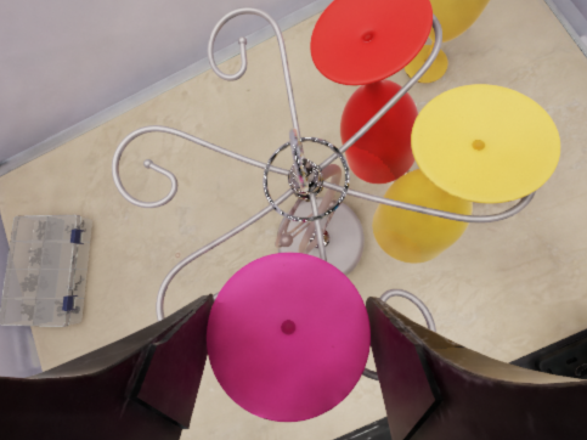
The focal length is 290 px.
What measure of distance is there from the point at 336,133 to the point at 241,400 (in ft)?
1.621

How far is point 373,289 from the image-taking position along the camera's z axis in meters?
0.481

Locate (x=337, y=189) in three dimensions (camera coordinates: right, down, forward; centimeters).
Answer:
(2.8, -1.9, 19.0)

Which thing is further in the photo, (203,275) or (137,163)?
(137,163)

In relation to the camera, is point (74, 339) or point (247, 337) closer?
point (247, 337)

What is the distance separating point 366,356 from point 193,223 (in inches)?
18.59

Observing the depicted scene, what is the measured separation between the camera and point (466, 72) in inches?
21.10

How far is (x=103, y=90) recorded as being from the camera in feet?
1.929

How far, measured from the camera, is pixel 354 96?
26.2 cm

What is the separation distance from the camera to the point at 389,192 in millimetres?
270

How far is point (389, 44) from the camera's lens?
0.187 meters

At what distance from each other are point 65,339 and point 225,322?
0.580 metres

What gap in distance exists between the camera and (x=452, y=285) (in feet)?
1.540

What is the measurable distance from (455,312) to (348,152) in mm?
337

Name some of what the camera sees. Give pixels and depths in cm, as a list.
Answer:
- red wine glass (399, 9): 18.9 cm
- pink wine glass (289, 322): 14.0 cm
- silver wine glass rack (326, 238): 47.9 cm
- yellow wine glass (461, 129): 17.4 cm
- clear plastic organizer box (54, 243): 52.1 cm

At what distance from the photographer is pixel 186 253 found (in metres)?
0.530

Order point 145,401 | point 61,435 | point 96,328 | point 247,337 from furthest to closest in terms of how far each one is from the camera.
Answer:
point 96,328 > point 247,337 > point 145,401 > point 61,435

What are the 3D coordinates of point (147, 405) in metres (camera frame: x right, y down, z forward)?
(-0.043, 0.054, 0.082)
